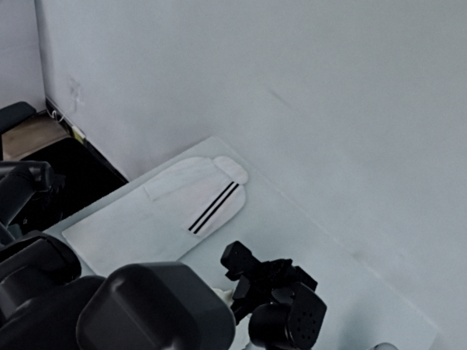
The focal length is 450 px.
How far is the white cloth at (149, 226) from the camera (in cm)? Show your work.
Physical span ≈ 50.7 cm
Edges: (87, 264), (245, 170)
Span in pixels = √((245 − 87)² + (264 − 170)²) = 184 px
Depth = focal length × physical span / span in pixels = 450 × 50.7 / 184 = 124.0 cm
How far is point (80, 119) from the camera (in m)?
2.156
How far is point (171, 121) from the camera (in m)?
1.658
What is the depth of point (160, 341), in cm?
46.8
